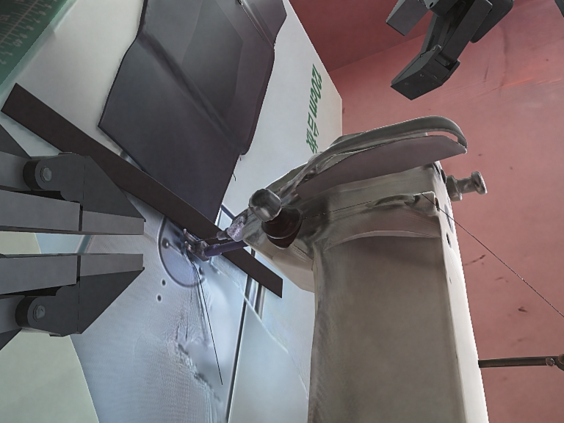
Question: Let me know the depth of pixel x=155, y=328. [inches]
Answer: Looks like 12.8 in.

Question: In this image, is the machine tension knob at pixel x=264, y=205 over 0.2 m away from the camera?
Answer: Yes.

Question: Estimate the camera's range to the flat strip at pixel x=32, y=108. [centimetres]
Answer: Somewhere near 28.0 cm.

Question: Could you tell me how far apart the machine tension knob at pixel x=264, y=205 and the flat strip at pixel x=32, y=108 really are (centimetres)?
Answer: About 16.0 cm apart.

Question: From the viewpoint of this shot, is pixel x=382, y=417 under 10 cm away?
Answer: No.

